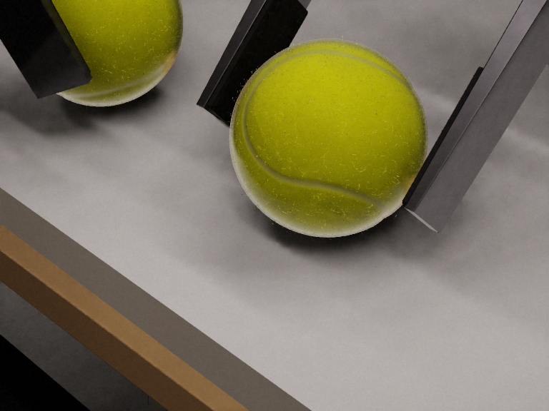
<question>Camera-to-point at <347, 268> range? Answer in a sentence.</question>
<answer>It's roughly 46.3 cm from the lens.</answer>
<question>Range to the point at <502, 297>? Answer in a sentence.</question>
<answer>Its depth is about 44.7 cm.</answer>
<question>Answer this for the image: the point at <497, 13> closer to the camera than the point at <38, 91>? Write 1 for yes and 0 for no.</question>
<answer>0</answer>
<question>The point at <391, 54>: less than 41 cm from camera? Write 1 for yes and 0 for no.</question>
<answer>0</answer>
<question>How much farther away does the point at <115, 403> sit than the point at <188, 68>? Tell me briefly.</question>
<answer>47.2 cm behind.</answer>
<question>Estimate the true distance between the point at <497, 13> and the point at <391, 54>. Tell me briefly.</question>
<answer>Around 6.1 cm, point to point.</answer>
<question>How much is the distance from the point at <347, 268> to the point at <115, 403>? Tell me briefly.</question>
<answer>~62.4 cm</answer>
